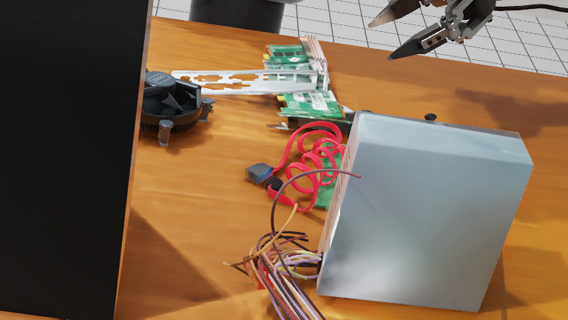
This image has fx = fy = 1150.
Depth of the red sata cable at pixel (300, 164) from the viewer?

~108.7cm

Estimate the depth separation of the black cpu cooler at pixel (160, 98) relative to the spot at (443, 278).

~20.1cm

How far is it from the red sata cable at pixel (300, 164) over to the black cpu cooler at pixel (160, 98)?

~18.2cm

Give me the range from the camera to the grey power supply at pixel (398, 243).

~95.2cm

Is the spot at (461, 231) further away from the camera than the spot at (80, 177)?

yes

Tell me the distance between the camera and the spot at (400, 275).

~97.1cm

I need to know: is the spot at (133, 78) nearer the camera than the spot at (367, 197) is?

yes

